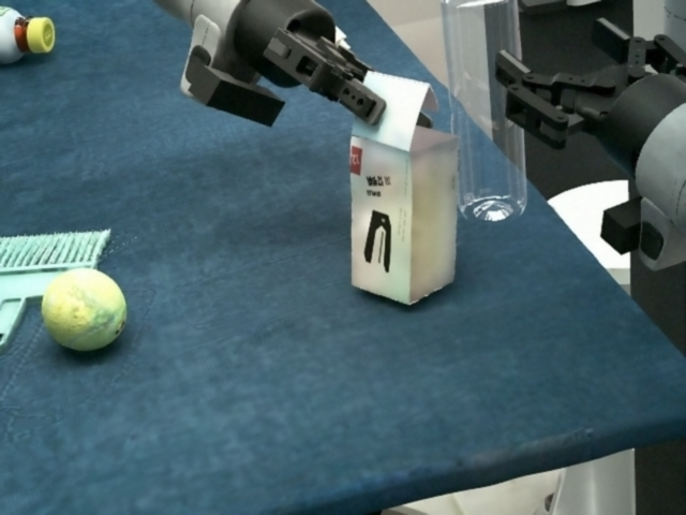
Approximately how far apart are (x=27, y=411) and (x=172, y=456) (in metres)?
0.138

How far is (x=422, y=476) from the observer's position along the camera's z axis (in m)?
1.096

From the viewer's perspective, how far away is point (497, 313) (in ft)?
4.146

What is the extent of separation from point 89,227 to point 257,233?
0.162 m

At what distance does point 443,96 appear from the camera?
1645 millimetres

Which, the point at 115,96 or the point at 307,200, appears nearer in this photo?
the point at 307,200

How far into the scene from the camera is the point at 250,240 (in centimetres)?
141.4

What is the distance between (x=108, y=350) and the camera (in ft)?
4.192

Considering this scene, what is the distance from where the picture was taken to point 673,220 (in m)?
1.113

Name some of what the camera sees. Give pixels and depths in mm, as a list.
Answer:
- yellow green ball [88, 294]: 1244 mm
- white cardboard box [413, 160]: 1229 mm

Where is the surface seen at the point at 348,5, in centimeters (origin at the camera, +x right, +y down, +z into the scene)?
(0.7, -29.6, 190.4)

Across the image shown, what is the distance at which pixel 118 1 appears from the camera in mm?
2007

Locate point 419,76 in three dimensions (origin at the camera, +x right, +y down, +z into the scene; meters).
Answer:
(0.080, -0.189, 1.695)

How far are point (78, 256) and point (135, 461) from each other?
12.31 inches

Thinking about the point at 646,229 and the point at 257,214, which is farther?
the point at 257,214

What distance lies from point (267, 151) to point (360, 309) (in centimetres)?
32.9

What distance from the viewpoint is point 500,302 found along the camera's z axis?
4.196 feet
